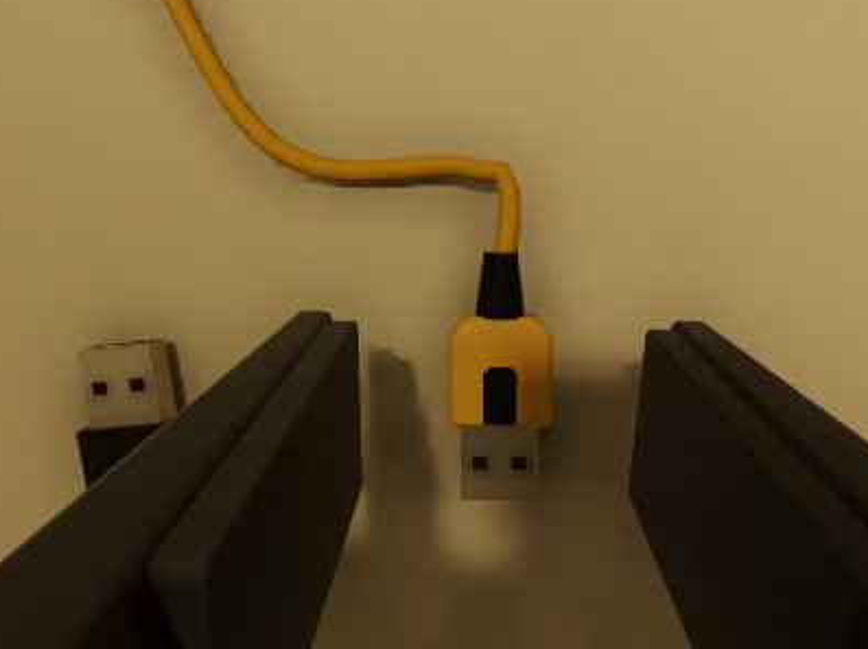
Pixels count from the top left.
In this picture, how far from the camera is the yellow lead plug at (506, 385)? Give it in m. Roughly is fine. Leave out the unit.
0.09
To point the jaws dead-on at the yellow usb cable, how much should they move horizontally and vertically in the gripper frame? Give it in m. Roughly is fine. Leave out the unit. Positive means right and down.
-0.02, -0.03
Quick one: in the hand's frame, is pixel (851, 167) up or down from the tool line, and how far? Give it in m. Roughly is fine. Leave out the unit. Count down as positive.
-0.03
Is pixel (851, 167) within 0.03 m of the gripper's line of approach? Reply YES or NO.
NO
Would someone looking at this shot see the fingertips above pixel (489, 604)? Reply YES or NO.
YES
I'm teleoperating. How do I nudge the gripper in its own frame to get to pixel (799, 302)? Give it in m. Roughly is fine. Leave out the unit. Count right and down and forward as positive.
0.05, -0.01, 0.03
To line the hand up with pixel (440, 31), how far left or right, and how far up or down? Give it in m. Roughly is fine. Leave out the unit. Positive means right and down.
-0.01, -0.05
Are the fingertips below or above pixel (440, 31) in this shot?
below
